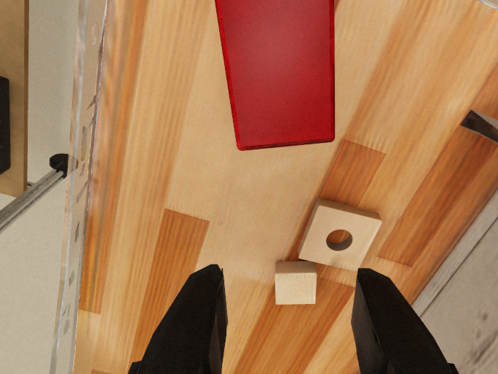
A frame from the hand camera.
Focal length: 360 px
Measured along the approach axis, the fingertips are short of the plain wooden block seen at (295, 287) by 9.2 cm.
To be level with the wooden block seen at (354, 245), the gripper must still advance 9.7 cm.
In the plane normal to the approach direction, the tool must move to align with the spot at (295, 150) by 0.7 cm to the right and 1.3 cm up.
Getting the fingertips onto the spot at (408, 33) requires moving 6.4 cm to the right, 7.7 cm up and 10.7 cm forward.
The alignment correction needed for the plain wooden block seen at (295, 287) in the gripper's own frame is 0.9 cm to the right and 8.5 cm down.
